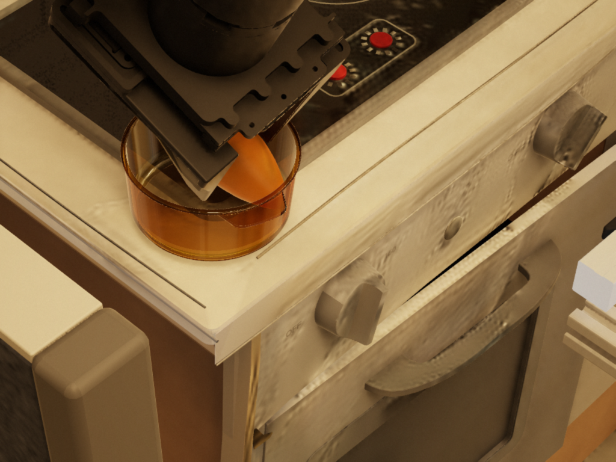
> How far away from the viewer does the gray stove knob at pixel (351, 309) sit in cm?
90.2 centimetres
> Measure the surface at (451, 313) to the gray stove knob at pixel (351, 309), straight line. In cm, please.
13.8 centimetres
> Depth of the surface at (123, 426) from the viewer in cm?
48.6 centimetres
